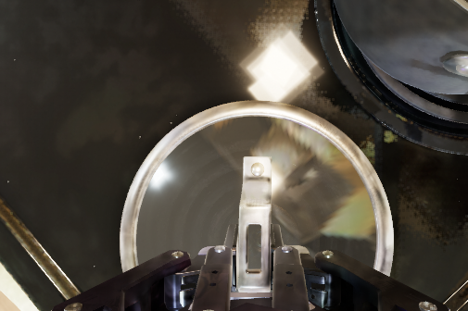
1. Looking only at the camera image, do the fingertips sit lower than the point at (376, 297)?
No
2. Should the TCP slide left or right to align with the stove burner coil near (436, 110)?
Right
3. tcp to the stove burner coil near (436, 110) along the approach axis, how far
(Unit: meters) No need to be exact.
~0.05 meters
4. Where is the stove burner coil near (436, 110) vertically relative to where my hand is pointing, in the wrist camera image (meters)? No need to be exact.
0.08 meters up
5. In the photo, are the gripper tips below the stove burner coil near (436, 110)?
Yes
